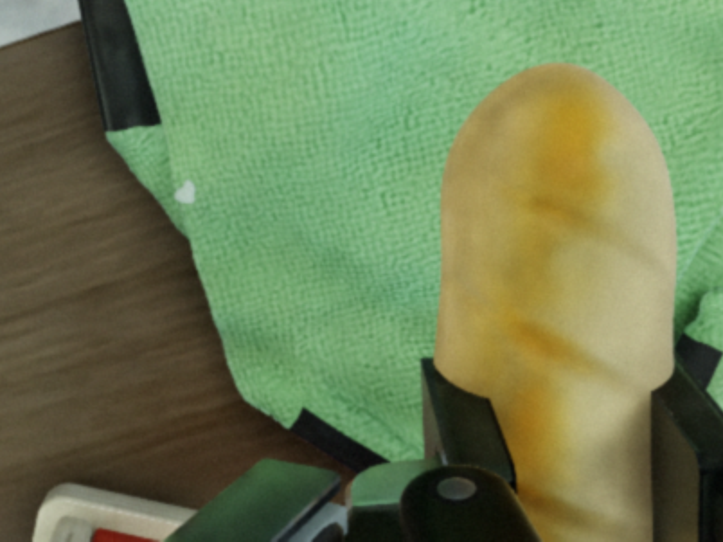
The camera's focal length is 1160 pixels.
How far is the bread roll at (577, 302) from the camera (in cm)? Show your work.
Physical span ~ 3.0 cm
Opposite edges: (439, 299), (674, 305)
Span in pixels = sqrt((674 - 439)**2 + (305 - 299)**2) = 235 px
Distance from the camera = focal length * physical span / span in pixels = 1160 * 3.0 / 235 = 14.8 cm
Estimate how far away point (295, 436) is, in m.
0.31
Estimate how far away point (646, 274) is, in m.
0.14
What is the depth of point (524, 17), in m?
0.28
